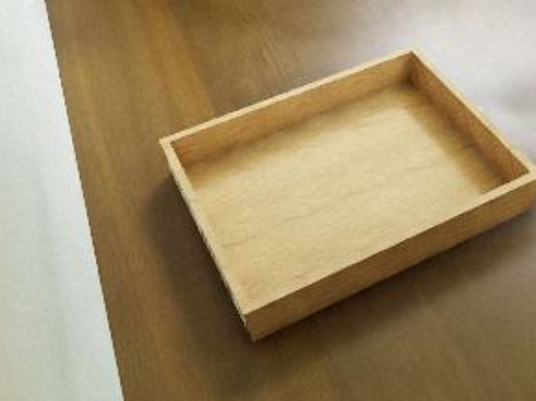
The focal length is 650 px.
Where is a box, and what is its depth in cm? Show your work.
Location: (298, 241)
Opposite edges: (205, 241), (482, 108)
Size in the image = √((482 - 205)² + (241 - 108)²) = 307 px
Real size ≈ 28.8 cm
Distance = focal length · real size / size in the image = 650 · 28.8 / 307 = 61.0 cm
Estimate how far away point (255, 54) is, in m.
0.765
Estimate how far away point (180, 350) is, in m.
0.521
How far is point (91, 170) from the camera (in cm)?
65.3
